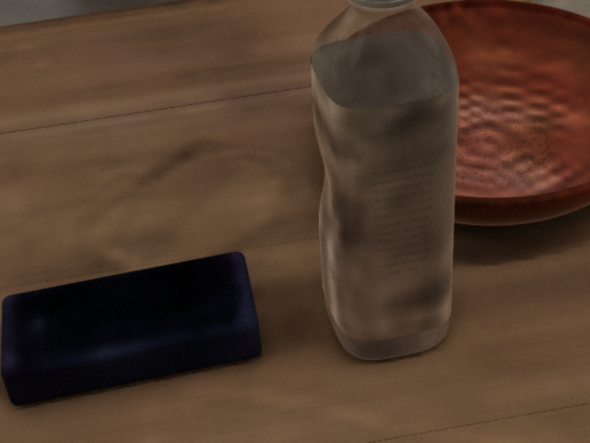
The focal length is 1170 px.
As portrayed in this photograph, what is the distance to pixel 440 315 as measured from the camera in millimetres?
593

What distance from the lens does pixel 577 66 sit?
75.8 centimetres

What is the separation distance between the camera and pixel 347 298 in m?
0.58

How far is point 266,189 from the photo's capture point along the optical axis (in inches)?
28.55

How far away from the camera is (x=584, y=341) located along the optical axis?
60.9cm

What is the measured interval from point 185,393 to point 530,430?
0.572ft

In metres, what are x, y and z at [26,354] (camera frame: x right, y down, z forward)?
(-0.137, 0.068, 0.594)

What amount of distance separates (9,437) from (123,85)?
12.46 inches

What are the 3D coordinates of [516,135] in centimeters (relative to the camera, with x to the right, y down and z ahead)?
(13.9, -5.4, 73.4)

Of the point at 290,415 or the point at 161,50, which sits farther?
the point at 161,50

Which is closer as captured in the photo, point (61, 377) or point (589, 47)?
point (61, 377)

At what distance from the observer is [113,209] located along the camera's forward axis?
72.1cm

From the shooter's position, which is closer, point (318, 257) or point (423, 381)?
point (423, 381)

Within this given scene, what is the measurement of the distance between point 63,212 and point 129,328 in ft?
0.48

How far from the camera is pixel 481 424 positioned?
1.879 ft

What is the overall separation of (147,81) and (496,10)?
0.810 feet

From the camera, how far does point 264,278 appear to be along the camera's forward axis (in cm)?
66.4
